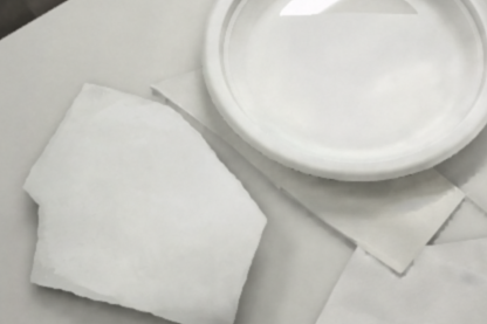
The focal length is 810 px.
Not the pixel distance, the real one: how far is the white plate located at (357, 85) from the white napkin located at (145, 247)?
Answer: ~20.0 cm.
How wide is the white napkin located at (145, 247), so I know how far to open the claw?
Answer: ~17.2 cm.
